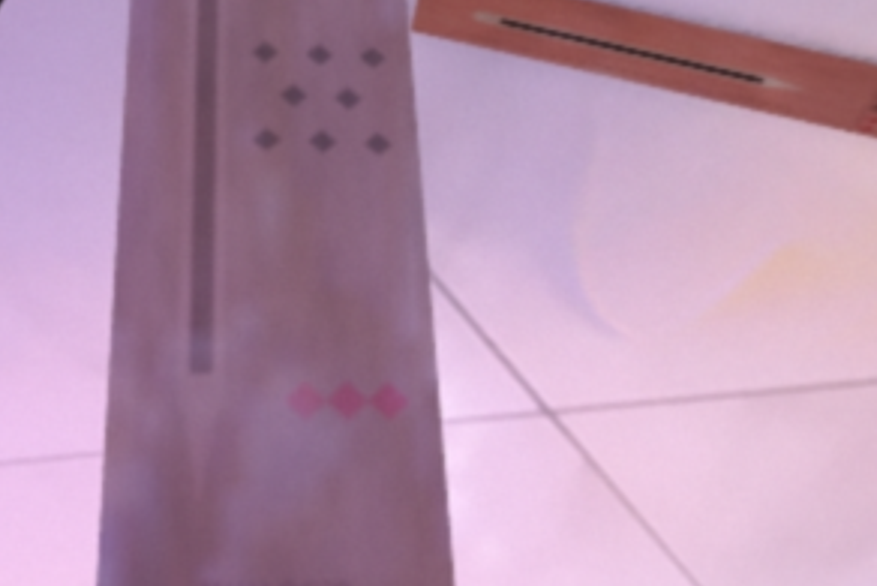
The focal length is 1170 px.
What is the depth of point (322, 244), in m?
0.119
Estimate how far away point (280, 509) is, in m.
0.107
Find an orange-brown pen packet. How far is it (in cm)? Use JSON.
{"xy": [653, 64], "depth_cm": 40.7}
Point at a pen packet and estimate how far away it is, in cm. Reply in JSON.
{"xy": [301, 563], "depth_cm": 10.5}
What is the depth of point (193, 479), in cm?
10.8
